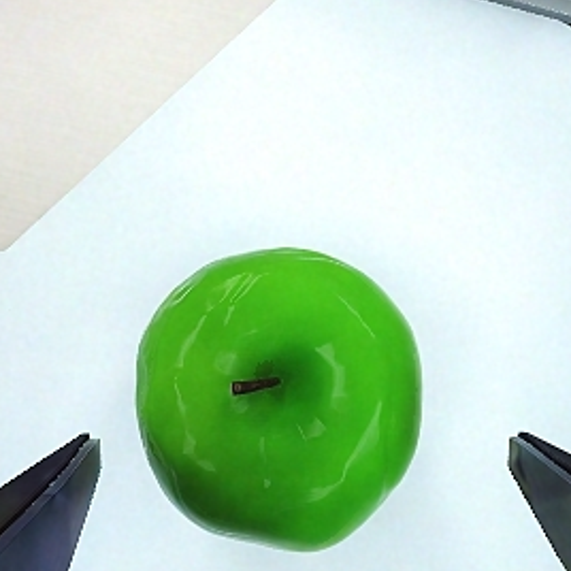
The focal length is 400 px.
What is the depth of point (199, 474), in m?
0.087
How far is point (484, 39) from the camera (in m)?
0.205
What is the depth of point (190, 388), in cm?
9.3
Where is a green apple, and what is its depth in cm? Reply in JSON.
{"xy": [329, 420], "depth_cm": 8.8}
